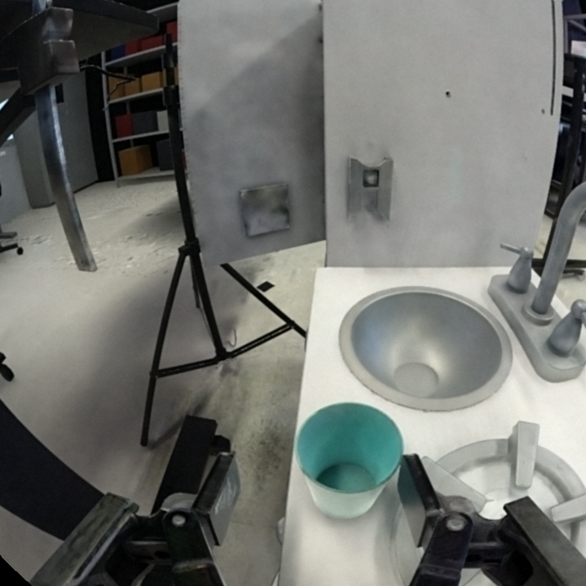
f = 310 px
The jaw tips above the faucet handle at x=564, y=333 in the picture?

nope

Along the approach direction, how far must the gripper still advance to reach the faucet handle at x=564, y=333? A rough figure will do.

9 cm

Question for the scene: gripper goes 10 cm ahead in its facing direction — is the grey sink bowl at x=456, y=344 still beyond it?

yep

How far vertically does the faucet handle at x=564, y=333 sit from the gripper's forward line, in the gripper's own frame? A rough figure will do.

up: 2 cm

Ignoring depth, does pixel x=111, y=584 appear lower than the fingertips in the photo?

yep

